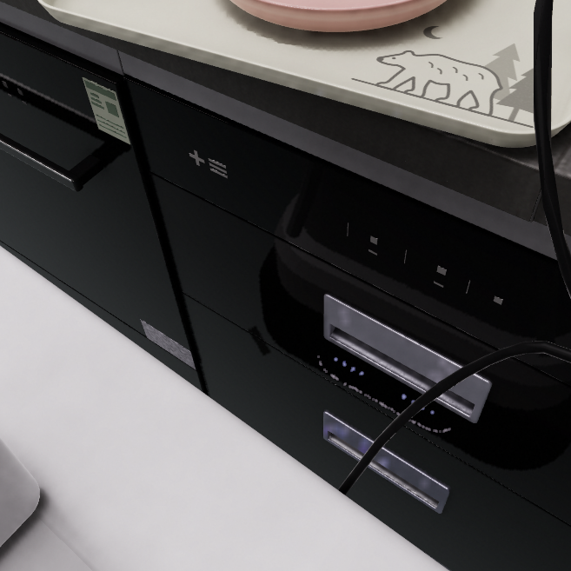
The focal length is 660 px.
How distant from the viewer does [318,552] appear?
0.32m

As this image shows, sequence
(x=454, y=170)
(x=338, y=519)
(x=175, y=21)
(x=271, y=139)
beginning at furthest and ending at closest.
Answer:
1. (x=271, y=139)
2. (x=175, y=21)
3. (x=454, y=170)
4. (x=338, y=519)

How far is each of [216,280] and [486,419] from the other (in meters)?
0.31

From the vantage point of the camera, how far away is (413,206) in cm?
46.2

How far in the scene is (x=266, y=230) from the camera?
0.60m

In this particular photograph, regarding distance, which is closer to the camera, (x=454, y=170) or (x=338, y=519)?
(x=338, y=519)

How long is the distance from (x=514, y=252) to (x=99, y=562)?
30.4 centimetres

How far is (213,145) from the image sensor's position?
1.826ft

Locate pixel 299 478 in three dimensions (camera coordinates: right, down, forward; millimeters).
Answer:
(7, 95, 338)

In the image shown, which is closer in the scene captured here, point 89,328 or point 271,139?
point 89,328

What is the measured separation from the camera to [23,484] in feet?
1.00

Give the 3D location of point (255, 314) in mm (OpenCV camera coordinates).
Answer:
(-34, 30, 736)

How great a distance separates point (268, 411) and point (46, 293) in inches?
21.71

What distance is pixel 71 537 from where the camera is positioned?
32.5 centimetres

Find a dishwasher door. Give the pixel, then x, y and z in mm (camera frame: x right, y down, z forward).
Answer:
[23,162], at (-335, -158, 826)

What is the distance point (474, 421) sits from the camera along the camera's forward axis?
608 millimetres

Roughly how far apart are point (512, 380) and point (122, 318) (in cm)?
64.0

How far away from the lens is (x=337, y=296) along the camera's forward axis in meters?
0.61
